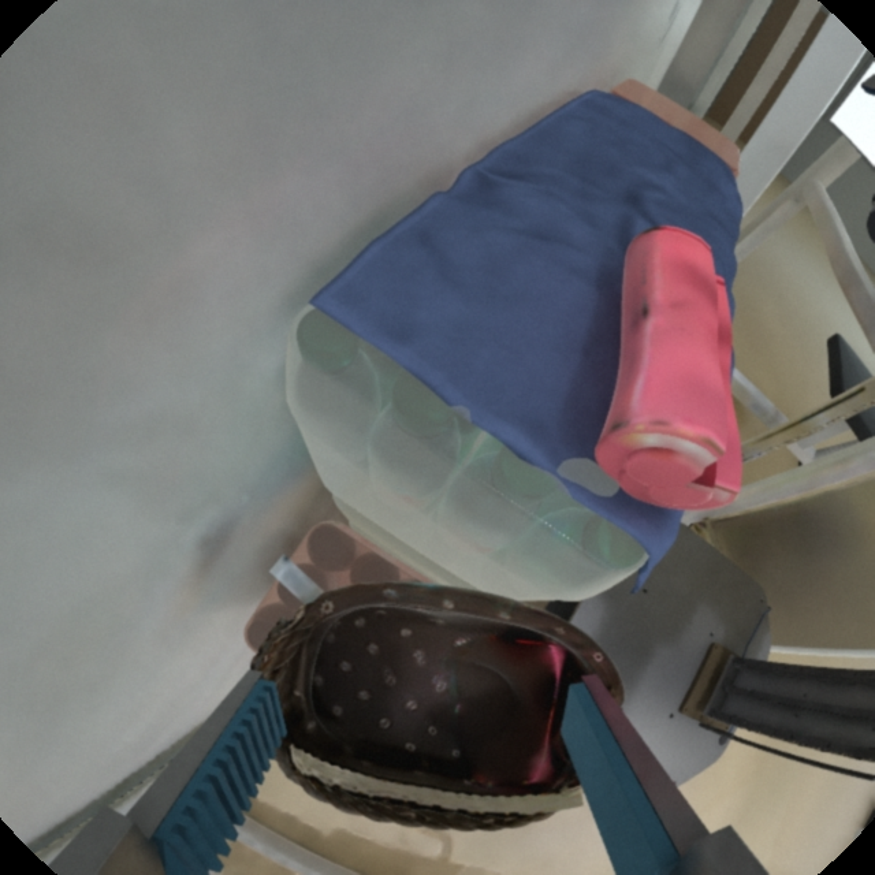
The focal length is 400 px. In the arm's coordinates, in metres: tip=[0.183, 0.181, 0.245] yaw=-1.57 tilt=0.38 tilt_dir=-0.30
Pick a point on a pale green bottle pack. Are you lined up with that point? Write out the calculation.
Pale green bottle pack: at (438, 486)
Going straight down, the gripper lands at: (398, 607)
Gap right in the picture ≈ 0.017 m
Gap up in the picture ≈ 0.075 m
Picture right, in the arm's axes = (cos(yaw), sin(yaw)) = (cos(-1.57), sin(-1.57)) = (0.001, -1.000)
Picture up, in the arm's axes = (-sin(yaw), cos(yaw)) = (1.000, 0.001)
Move = gap right × picture right + gap up × picture up = 0.017 × (0.001, -1.000) + 0.075 × (1.000, 0.001) = (0.075, -0.017) m
Goal = tip + move = (0.183, 0.181) + (0.075, -0.017) = (0.258, 0.164) m
Length of the move = √(0.075² + (-0.017)²) = 0.077 m
Lined up (within 0.02 m)? 0.077 ≥ 0.02, so no
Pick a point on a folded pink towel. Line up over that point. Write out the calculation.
Folded pink towel: at (692, 435)
Going straight down, the gripper lands at: (398, 607)
Gap right in the picture ≈ 0.096 m
Gap up in the picture ≈ 0.073 m
Picture right, in the arm's axes = (cos(yaw), sin(yaw)) = (cos(-1.57), sin(-1.57)) = (0.001, -1.000)
Picture up, in the arm's axes = (-sin(yaw), cos(yaw)) = (1.000, 0.001)
Move = gap right × picture right + gap up × picture up = 0.096 × (0.001, -1.000) + 0.073 × (1.000, 0.001) = (0.073, -0.096) m
Goal = tip + move = (0.183, 0.181) + (0.073, -0.096) = (0.256, 0.085) m
Length of the move = √(0.073² + (-0.096)²) = 0.121 m
Lined up to begin with (within 0.02 m)? 0.121 ≥ 0.02, so no
